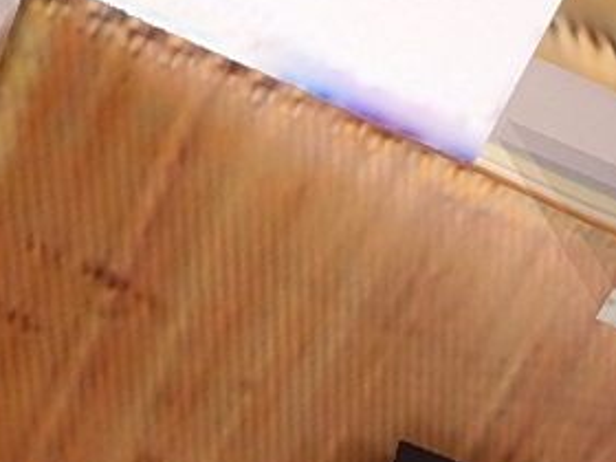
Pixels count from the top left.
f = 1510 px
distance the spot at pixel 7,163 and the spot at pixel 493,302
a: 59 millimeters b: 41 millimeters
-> b
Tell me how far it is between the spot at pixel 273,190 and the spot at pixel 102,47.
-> 18 millimeters.
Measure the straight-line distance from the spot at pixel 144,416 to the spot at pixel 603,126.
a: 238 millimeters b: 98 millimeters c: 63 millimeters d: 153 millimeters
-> c
